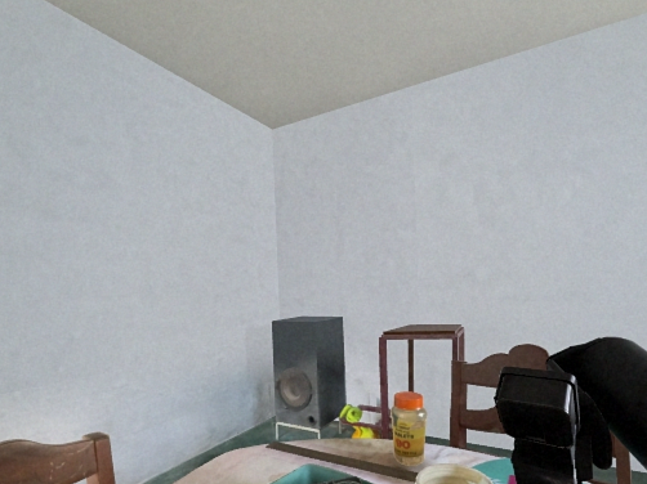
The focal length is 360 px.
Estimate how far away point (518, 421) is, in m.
0.244
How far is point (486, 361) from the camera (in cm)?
92.8
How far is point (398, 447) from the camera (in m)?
0.586
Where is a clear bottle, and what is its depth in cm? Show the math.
Position in the image: (409, 439)
Edge pixels: (406, 465), (409, 408)
Apparent span = sqrt((409 - 406)**2 + (465 - 408)**2) = 57 px
True span ~ 9.4 cm
Depth = focal length * true span / apparent span = 360 * 9.4 / 57 = 59.4 cm
